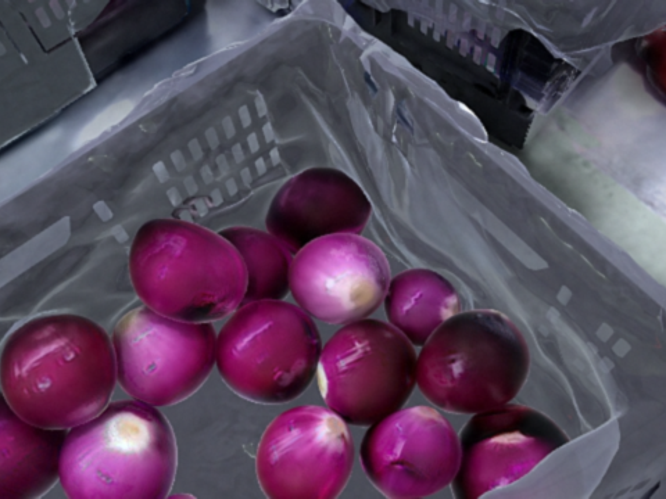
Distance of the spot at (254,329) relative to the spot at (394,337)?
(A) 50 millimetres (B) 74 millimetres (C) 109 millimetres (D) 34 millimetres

C

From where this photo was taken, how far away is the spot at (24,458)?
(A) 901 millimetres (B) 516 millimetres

B

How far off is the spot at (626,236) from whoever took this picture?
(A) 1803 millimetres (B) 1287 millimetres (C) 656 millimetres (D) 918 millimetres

C

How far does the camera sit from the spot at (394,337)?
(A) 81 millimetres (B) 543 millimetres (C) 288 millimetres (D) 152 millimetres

B

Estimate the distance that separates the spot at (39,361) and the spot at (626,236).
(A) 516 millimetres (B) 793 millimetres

A

